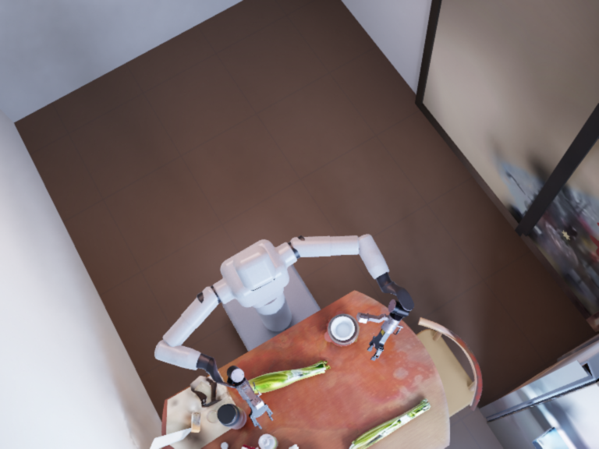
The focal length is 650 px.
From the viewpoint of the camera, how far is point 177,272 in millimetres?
4200

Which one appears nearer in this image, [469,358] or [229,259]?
[229,259]

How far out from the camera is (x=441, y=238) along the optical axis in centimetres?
414.4

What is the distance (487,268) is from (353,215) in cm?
89.6

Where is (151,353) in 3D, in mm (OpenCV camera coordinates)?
(-910, 795, 4027)

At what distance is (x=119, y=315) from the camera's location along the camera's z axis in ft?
13.55

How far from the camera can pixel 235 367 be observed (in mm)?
2799

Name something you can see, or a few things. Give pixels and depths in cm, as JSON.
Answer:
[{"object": "thin white sheet", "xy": [169, 439], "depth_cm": 305.6}, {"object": "chair", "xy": [448, 371], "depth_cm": 341.4}, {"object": "plastic bowl", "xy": [339, 331], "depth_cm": 317.3}]

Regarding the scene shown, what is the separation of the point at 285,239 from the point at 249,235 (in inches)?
9.36

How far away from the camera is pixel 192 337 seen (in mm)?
4043

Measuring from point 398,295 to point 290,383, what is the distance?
726 millimetres

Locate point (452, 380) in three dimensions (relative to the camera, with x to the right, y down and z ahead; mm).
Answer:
(796, 808, 3397)

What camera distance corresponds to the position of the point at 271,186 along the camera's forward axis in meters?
4.36

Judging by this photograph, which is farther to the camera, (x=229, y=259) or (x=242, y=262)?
(x=229, y=259)

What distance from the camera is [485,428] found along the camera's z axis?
3.73 metres

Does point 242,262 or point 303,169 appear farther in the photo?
point 303,169

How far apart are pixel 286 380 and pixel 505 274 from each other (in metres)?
1.68

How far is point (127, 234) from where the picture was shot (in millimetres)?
4321
